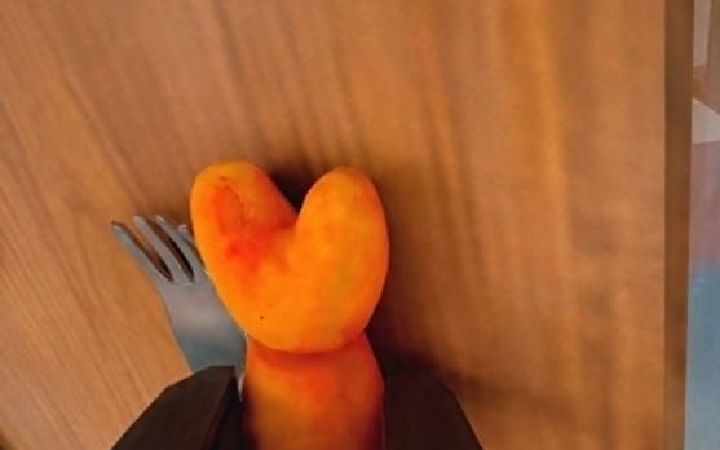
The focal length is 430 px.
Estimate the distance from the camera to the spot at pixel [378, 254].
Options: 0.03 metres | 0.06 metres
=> 0.06 metres
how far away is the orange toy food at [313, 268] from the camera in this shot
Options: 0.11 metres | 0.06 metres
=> 0.06 metres
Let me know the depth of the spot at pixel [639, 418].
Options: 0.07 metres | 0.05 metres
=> 0.07 metres
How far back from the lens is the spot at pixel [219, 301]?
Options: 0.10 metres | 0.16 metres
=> 0.10 metres
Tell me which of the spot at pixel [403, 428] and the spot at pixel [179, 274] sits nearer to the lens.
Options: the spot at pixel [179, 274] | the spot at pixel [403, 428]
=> the spot at pixel [403, 428]
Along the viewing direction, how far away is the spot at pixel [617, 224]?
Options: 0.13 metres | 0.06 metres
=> 0.06 metres
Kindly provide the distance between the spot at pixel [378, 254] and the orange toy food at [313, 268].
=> 0.01 metres
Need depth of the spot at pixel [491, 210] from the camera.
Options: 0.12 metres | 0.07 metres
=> 0.07 metres
